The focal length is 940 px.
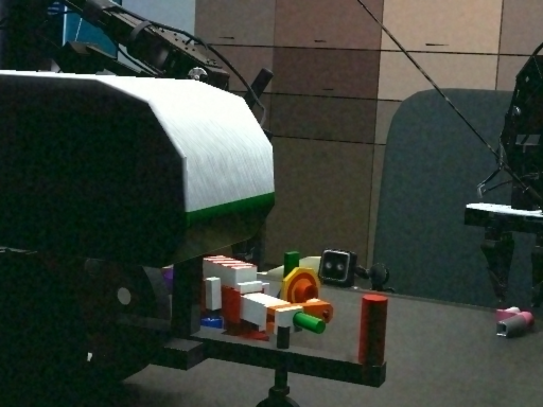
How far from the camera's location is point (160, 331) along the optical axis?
768mm

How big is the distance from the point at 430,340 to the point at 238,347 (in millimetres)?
413

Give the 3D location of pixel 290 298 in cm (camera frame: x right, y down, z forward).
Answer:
(2.2, 11.2, 110.4)

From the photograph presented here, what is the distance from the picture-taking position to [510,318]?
44.78 inches

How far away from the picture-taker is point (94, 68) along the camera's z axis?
1.775 meters

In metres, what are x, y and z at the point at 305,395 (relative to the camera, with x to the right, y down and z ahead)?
(0.032, 0.181, 0.880)

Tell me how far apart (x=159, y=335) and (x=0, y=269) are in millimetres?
137

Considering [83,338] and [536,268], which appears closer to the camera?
[83,338]

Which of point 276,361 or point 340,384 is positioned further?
point 340,384

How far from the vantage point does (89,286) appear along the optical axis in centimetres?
86.3

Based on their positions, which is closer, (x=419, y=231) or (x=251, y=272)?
(x=251, y=272)

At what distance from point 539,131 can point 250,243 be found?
14.77 inches

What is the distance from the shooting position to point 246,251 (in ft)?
3.583

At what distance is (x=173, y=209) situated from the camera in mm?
668

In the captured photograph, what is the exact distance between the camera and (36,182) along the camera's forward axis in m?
0.711

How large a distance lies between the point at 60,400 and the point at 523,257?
128.8cm

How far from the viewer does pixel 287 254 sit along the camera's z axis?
43.91 inches
